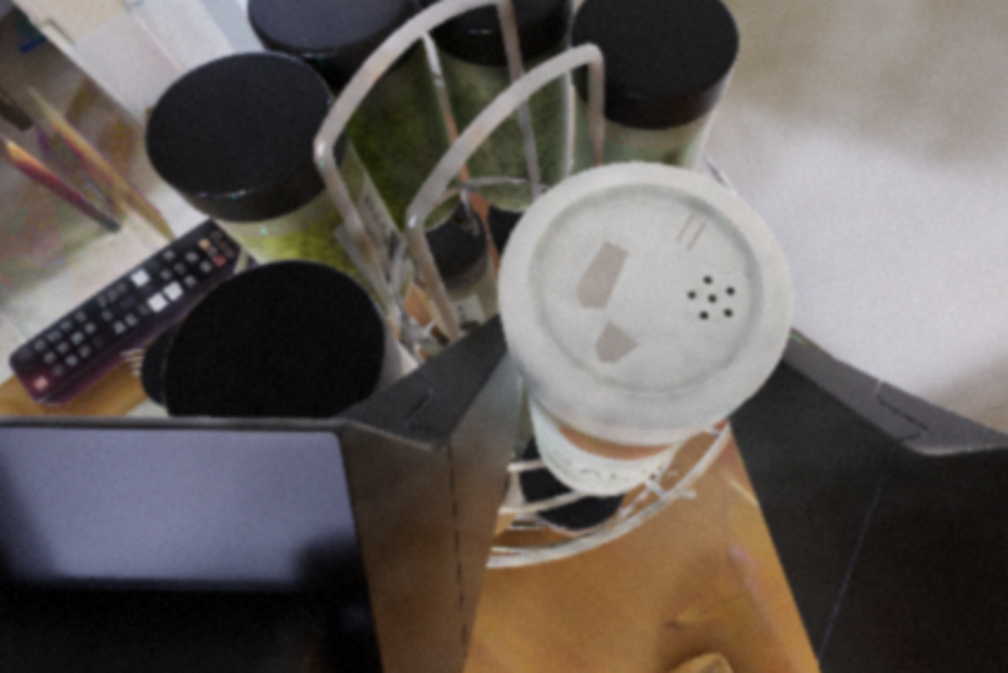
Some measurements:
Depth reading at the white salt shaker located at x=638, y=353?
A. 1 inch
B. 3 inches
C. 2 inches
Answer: B
